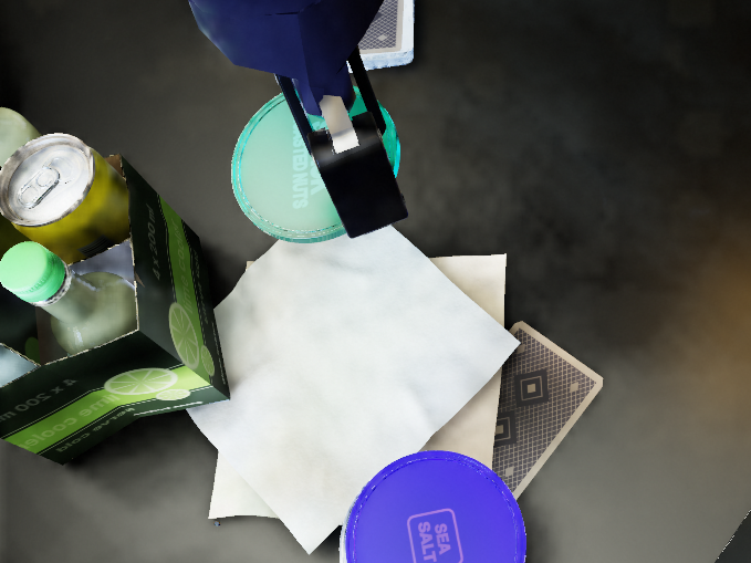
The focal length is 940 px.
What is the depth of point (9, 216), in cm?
47.6
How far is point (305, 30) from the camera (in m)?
0.336
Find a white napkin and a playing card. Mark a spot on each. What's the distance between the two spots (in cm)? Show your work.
White napkin: pixel (321, 413), depth ≈ 54.9 cm
Playing card: pixel (523, 427), depth ≈ 53.3 cm
Offset in the image plane ≈ 11.6 cm
Depth offset = 54.9 − 53.3 = 1.6 cm
Straight-line distance = √(offset in the image plane² + depth offset²) = √(11.6² + 1.6²) = 11.7 cm
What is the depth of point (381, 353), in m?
0.557
